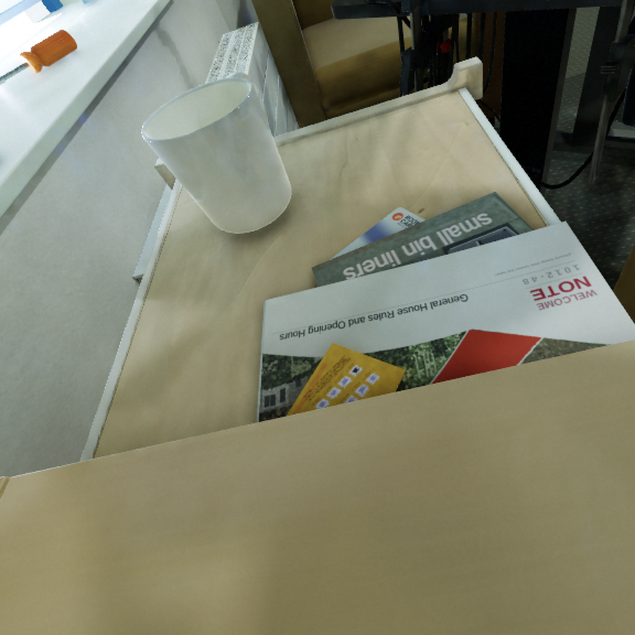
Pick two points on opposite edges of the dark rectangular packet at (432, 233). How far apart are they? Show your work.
True span ≈ 15.8 cm
Edges: (312, 268), (514, 210)
Span in the image = √((514 − 312)² + (268 − 210)²) = 210 px
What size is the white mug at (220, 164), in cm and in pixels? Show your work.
True span ≈ 12.6 cm
Edges: (190, 89), (248, 232)
Span in the image = √((248 − 190)² + (232 − 89)²) = 154 px
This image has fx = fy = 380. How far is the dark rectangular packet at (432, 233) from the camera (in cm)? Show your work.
Depth = focal length × true span / span in the image = 380 × 15.8 / 210 = 28.6 cm
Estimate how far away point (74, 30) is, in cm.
79.4
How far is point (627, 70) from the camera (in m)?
0.416
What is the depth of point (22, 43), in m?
0.872
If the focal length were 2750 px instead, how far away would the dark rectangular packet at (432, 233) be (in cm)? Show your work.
Depth = focal length × true span / span in the image = 2750 × 15.8 / 210 = 206.9 cm
